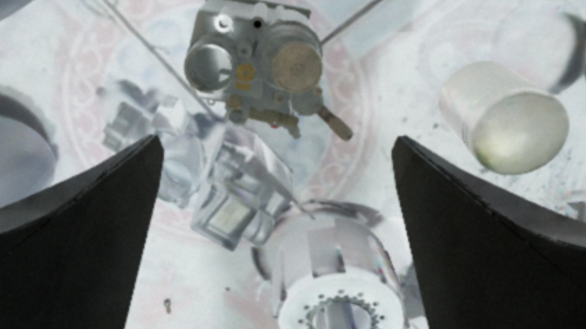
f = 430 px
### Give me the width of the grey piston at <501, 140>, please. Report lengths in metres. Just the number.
0.058

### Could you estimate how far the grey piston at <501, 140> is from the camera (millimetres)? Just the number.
264

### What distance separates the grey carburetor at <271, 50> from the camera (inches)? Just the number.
8.6

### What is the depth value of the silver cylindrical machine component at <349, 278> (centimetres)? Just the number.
30.0

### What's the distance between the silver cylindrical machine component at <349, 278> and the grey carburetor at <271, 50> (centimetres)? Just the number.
17.5

